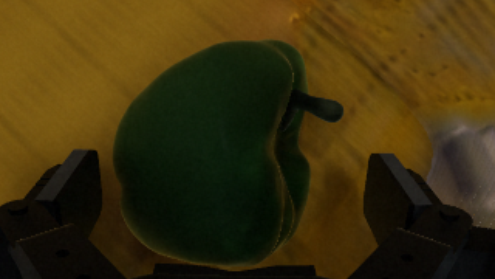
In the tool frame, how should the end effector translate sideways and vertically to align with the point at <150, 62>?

left by 3.4 cm, up by 2.5 cm

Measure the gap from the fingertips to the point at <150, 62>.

6.5 cm

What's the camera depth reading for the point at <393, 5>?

16.7 cm

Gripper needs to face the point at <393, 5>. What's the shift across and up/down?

right by 6.0 cm, up by 5.2 cm

